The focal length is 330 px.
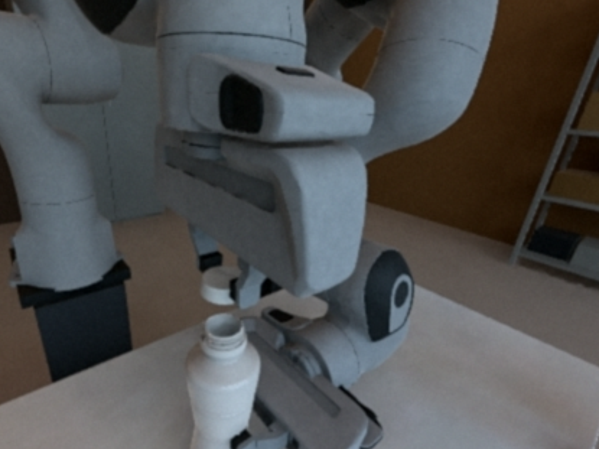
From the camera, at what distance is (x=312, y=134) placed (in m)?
0.15

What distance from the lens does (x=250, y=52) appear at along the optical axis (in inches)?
6.35

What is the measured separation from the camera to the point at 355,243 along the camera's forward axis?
0.568 feet

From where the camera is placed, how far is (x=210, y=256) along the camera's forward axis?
0.26m

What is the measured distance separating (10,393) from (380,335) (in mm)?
1417

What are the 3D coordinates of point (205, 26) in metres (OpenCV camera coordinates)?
(-0.046, -0.094, 0.154)

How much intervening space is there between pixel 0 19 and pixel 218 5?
401mm

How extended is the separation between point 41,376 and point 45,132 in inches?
48.44

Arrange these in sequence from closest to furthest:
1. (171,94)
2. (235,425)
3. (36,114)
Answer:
(171,94)
(235,425)
(36,114)

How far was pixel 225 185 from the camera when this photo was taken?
0.20 metres

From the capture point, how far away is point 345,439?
0.959ft

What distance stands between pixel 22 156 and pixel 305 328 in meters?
0.45

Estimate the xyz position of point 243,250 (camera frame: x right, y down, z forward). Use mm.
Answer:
(-34, 16, 191)

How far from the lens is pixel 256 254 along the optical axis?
182mm

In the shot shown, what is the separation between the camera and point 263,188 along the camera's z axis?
0.17 meters

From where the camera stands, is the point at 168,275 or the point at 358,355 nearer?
the point at 358,355

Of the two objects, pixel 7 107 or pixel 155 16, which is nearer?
pixel 155 16
